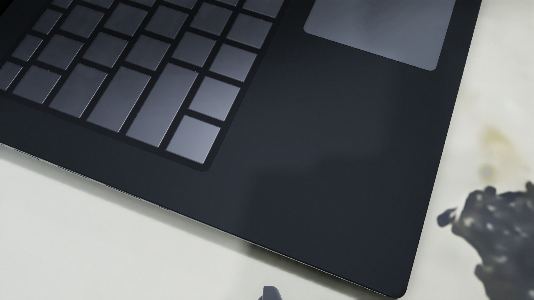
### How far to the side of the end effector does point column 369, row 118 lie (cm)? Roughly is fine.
4 to the right

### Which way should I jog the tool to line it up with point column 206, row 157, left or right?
left

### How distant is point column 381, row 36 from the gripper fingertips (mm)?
134

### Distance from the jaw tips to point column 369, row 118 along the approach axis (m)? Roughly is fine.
0.09

